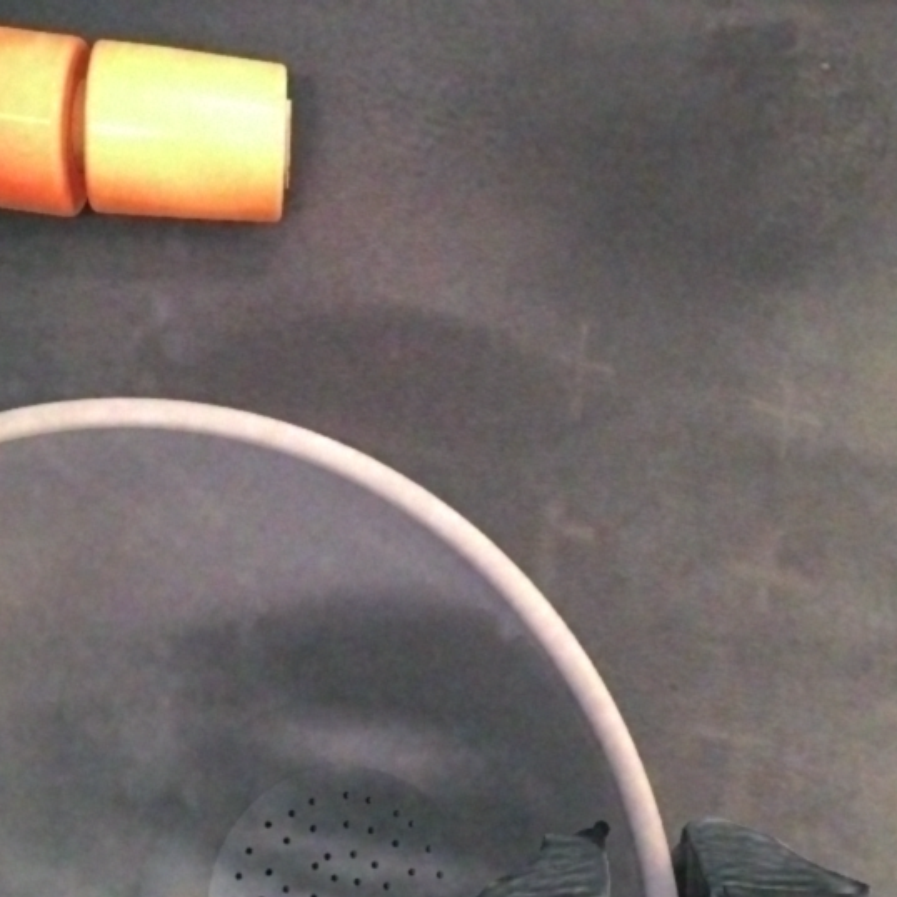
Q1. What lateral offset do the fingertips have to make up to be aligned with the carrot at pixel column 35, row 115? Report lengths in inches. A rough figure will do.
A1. Left: 5 inches

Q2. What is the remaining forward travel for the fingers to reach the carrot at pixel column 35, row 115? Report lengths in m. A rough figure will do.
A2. 0.14 metres

